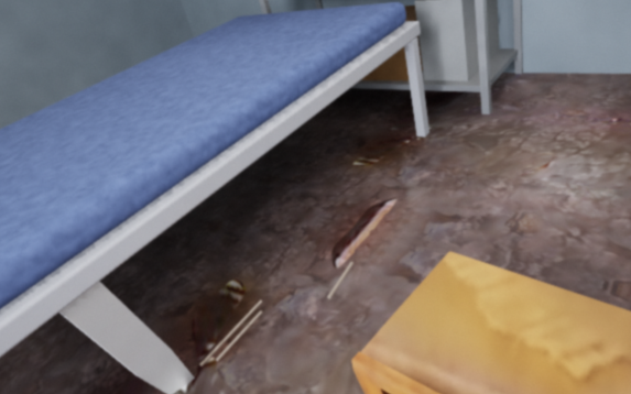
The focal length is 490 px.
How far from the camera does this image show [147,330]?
100.3 centimetres

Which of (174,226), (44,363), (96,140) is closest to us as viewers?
(96,140)

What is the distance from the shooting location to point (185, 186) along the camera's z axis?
1.025 meters

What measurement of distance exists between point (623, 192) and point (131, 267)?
57.61 inches

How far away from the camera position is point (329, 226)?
151.5 centimetres

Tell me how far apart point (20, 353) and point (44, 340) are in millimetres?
65

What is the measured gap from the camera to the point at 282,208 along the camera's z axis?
1.664 meters

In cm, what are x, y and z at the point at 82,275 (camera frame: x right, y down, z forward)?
(-40.8, 13.7, 86.4)

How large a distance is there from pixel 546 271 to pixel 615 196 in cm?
35.6

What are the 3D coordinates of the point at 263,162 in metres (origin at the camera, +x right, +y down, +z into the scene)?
(-0.210, -0.141, 1.993)

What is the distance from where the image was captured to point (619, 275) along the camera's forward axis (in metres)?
1.097

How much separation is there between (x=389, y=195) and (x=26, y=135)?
3.460 ft

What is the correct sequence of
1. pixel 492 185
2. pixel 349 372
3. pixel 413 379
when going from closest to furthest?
pixel 413 379
pixel 349 372
pixel 492 185

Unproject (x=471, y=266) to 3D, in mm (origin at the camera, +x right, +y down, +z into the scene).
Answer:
(299, 134, 942)

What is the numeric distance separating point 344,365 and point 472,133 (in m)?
1.066

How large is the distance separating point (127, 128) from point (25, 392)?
701 millimetres

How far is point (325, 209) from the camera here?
1.597 metres

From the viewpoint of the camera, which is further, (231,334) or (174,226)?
(174,226)

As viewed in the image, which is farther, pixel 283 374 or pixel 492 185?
pixel 492 185

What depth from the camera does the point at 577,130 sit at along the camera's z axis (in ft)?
5.385

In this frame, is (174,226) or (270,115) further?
(174,226)

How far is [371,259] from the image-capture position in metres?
1.340

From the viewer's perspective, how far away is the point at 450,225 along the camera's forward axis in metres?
1.382
